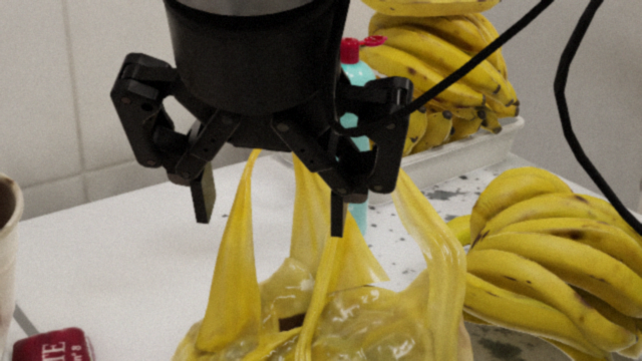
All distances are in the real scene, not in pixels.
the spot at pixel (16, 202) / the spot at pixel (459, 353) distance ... 0.391 metres
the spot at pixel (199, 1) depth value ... 0.363 metres
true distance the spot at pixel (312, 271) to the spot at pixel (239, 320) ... 0.074 metres
